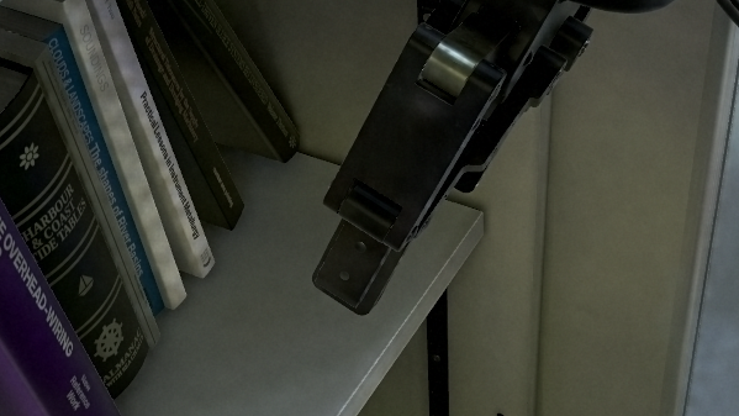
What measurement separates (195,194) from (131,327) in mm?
119

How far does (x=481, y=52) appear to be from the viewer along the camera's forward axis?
0.337 metres

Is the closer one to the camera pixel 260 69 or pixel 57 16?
pixel 57 16

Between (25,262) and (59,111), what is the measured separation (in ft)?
0.259

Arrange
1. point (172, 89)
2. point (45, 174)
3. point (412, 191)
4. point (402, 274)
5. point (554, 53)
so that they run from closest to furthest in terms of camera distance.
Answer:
point (412, 191), point (554, 53), point (45, 174), point (172, 89), point (402, 274)

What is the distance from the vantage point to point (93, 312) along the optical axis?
2.280ft

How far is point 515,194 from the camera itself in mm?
835

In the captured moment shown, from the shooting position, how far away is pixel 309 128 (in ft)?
2.937

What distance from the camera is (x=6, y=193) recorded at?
1.995ft

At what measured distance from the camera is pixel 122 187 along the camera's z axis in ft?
2.356

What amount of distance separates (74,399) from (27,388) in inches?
1.15

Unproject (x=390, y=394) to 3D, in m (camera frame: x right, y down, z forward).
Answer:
(0.017, 0.150, 1.044)

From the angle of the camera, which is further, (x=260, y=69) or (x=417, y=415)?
(x=417, y=415)

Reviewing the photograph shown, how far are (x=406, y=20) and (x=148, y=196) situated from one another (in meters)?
0.192

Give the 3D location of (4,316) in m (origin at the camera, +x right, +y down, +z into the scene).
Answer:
(-0.173, 0.051, 0.600)

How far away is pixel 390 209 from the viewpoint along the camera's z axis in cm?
35.2

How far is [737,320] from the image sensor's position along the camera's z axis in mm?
1068

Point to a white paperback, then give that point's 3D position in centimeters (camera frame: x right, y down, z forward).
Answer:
(135, 184), at (-13.2, -1.3, 71.8)
